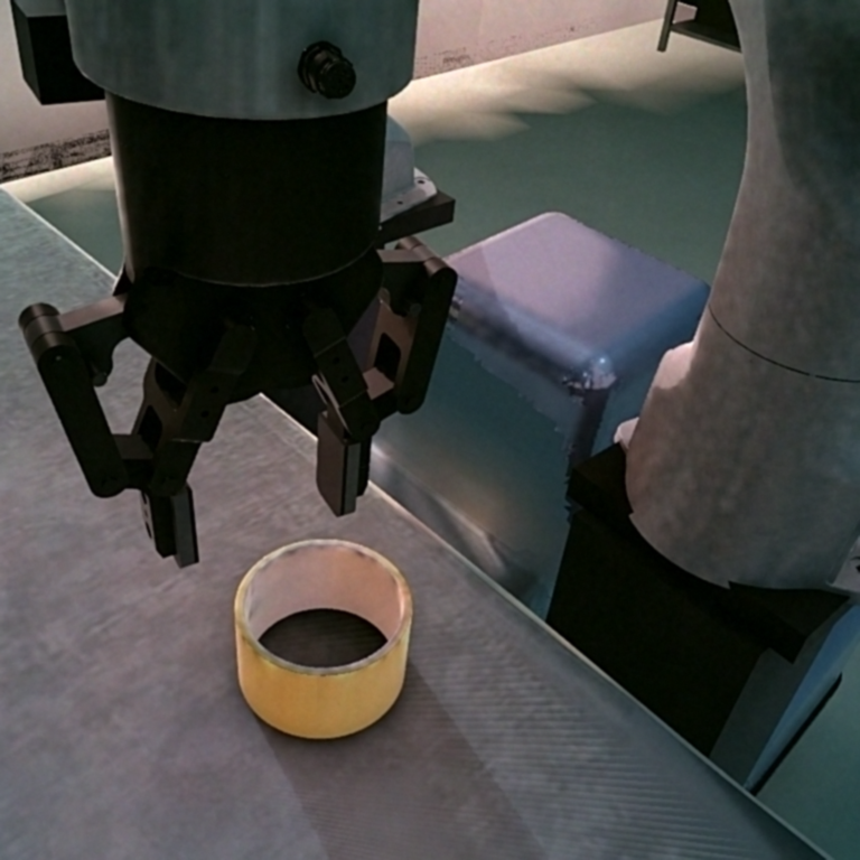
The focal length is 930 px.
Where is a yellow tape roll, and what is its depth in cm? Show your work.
Location: (367, 683)
Endpoints: (323, 539), (323, 737)
Size in the image = 737 - 539 = 198 px
Actual size: about 9.8 cm
Distance from the camera = focal length * actual size / size in the image = 930 * 9.8 / 198 = 46.0 cm
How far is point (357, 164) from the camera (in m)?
0.242
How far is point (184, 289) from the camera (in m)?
0.264
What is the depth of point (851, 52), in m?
0.401
